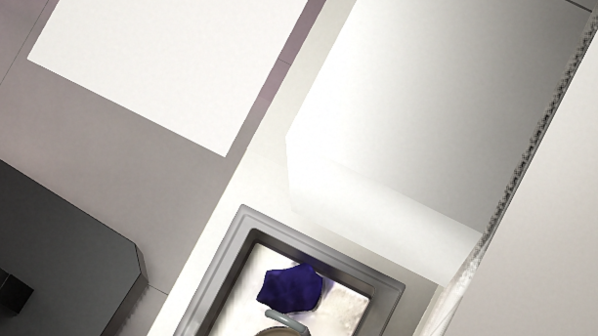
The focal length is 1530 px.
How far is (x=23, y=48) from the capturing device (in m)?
4.743

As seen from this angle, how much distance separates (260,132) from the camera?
387.8 centimetres

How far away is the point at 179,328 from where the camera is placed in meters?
3.776

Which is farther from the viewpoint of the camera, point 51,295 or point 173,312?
point 51,295

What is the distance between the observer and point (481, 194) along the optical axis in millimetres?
2368

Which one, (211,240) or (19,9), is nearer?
(211,240)

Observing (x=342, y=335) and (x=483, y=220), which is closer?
(x=483, y=220)

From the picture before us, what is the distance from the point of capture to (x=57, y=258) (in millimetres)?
4355

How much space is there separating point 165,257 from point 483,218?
235.7 cm

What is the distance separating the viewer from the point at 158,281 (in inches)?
180.86

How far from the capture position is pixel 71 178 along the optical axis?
4659mm

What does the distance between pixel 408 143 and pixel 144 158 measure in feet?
7.785

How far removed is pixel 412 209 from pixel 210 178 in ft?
7.416

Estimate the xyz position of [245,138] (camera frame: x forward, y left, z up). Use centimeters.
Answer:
(468.0, 16.2, 9.1)

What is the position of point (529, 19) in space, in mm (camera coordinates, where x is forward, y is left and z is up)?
(2424, -363, 235)

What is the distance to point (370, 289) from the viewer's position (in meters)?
3.865

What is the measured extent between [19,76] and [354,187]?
2439 millimetres
